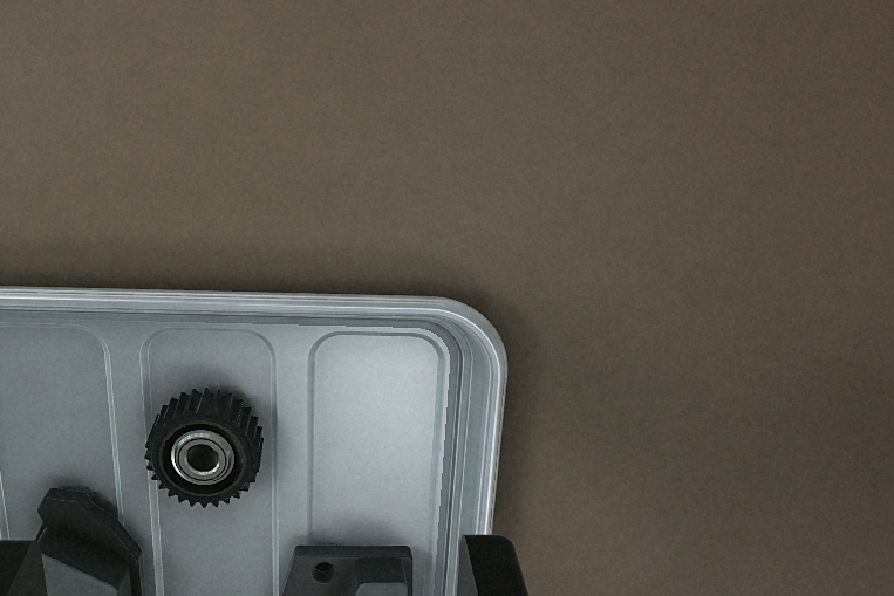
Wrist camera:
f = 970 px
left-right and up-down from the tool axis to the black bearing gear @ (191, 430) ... 23 mm to the left / 35 mm down.
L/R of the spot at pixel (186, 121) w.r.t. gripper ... Left.
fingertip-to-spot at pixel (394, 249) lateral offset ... 26 mm to the right.
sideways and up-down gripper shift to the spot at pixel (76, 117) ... 47 mm to the left / 38 mm up.
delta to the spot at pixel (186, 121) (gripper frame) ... 22 mm to the left / 38 mm up / 114 mm forward.
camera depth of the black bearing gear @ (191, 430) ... 237 mm.
